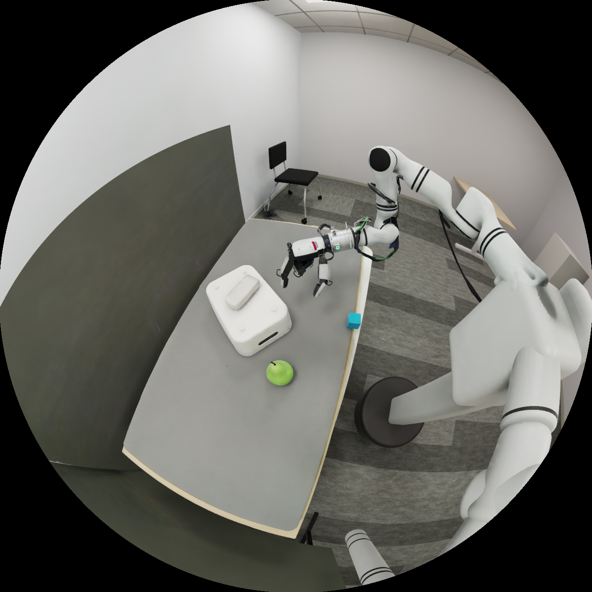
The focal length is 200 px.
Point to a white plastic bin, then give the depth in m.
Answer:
(244, 321), 0.562 m

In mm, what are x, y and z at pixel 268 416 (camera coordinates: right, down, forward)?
(-76, 330, 488)

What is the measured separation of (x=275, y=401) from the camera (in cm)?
51.5

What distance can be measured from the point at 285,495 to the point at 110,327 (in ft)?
2.472

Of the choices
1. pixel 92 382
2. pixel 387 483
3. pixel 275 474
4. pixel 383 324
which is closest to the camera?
pixel 275 474

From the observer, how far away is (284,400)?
0.518 meters

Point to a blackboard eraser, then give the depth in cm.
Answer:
[240,291], 58.4 cm

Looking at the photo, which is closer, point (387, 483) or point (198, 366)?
point (198, 366)

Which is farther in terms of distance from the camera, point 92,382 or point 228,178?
point 228,178

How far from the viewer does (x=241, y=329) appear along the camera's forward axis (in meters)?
0.543

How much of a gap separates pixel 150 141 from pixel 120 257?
0.946m

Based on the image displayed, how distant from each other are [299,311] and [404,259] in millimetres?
1819

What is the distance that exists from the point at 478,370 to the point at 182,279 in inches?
42.08

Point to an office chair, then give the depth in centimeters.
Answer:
(298, 180), 205.9 centimeters

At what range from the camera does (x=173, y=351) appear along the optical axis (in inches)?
23.22

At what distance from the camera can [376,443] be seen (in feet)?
2.825

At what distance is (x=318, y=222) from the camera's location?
2.349 meters

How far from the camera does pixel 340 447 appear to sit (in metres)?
1.010

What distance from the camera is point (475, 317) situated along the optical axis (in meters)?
0.312

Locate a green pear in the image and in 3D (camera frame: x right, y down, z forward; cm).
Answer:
(283, 373), at (-3.3, 19.8, 50.1)

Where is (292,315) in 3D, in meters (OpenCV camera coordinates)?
(-0.013, 0.064, 0.682)
